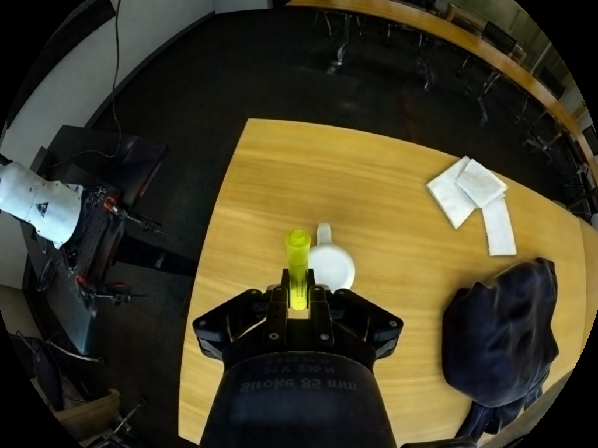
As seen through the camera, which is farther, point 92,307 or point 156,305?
point 156,305

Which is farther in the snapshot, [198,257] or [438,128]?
[438,128]

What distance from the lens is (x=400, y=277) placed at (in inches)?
13.74

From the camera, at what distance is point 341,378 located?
58mm

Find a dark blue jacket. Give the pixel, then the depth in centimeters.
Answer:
(493, 343), 23.1 centimeters

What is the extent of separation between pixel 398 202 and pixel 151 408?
174.4 cm

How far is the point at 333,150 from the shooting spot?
436 millimetres

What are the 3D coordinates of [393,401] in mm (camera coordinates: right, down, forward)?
(174, 327, 272)

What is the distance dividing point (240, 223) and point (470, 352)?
1.629 feet

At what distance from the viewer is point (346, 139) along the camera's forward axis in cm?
44.5

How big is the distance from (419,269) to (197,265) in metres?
0.88

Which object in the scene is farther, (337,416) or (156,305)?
(156,305)

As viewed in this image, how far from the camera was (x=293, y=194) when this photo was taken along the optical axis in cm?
40.4

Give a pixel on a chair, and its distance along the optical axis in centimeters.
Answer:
(101, 360), 82.5 centimeters

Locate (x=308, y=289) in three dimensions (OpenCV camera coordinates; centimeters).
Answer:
(0.8, 5.2, 16.6)

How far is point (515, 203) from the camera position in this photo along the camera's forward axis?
15.41 inches

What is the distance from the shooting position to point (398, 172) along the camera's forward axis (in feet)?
1.37

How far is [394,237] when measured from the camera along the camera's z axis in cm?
37.3

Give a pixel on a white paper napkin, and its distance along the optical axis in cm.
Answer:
(499, 229), 36.3 cm

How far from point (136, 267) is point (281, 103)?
1564 mm
